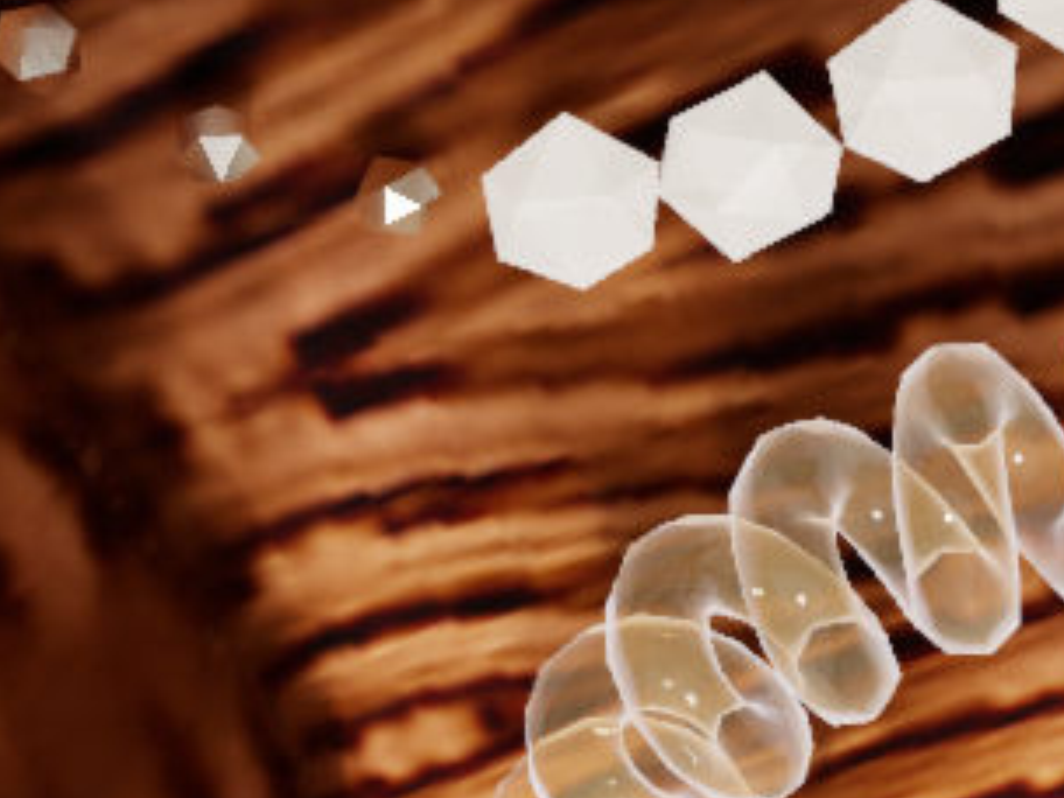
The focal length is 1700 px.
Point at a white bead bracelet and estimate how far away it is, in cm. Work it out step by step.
Pixel: (789, 166)
Edges: (493, 239), (1014, 65)
Apparent size = sqrt((1014 - 493)^2 + (239 - 65)^2) = 549 px
True size: about 1.6 cm
Depth = focal length * true size / apparent size = 1700 * 1.6 / 549 = 5.0 cm
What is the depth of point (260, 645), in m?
0.067
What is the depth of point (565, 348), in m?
0.060
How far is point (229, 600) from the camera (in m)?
0.065
